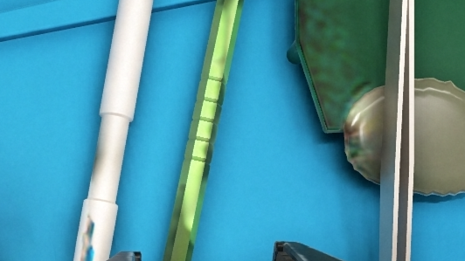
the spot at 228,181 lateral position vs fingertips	right by 1.2 cm
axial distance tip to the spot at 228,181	6.1 cm
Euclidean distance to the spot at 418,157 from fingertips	7.9 cm
